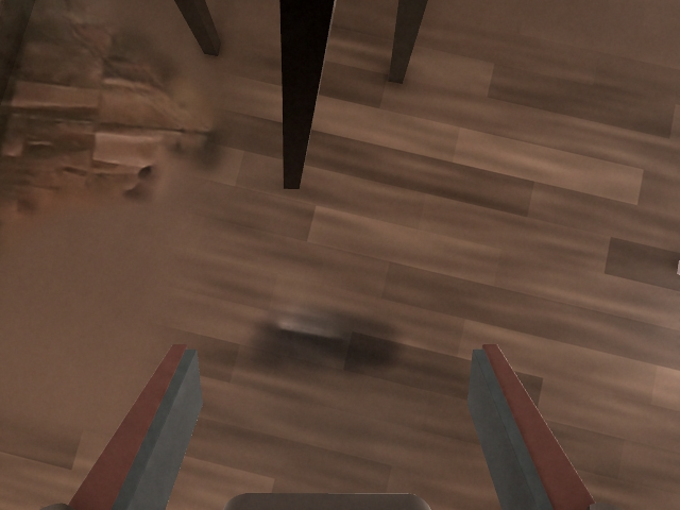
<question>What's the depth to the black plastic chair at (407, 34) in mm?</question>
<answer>808</answer>
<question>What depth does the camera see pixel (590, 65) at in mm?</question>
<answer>978</answer>
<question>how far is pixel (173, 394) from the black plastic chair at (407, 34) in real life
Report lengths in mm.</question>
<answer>760</answer>
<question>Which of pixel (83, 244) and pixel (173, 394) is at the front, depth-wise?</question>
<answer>pixel (173, 394)</answer>
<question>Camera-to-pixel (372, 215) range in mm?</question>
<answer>945</answer>
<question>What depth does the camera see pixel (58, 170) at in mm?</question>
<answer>957</answer>
